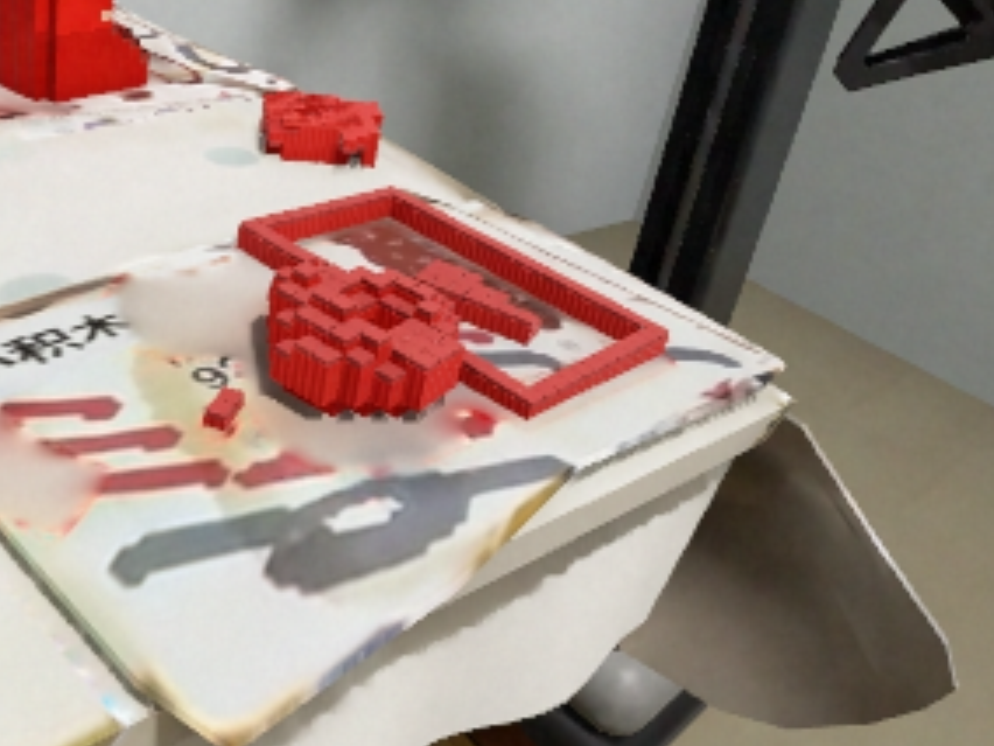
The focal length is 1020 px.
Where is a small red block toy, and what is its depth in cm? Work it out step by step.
Position in the image: (470, 302)
Edge pixels: (427, 268), (533, 339)
Size in pixels = √((533 - 427)² + (339 - 268)²) = 128 px
True size ≈ 5.0 cm
Depth = focal length · true size / size in pixels = 1020 · 5.0 / 128 = 39.8 cm
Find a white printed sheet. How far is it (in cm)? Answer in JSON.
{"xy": [99, 380], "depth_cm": 31.0}
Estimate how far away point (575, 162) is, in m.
2.255
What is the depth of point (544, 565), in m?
0.365
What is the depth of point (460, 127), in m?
1.943
